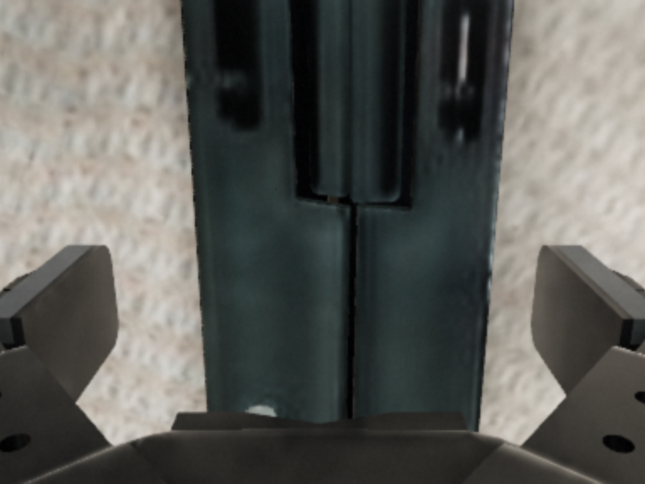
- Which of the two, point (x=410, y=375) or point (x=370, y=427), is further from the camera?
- Point (x=410, y=375).
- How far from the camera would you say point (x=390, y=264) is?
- 5.2 inches.
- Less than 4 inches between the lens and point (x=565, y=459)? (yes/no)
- Yes.
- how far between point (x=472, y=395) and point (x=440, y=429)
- 3.1 inches.
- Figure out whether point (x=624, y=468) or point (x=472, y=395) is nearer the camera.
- Point (x=624, y=468).
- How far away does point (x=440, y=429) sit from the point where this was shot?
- 2.6 inches.
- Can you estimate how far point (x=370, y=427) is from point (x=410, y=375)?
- 3.0 inches.
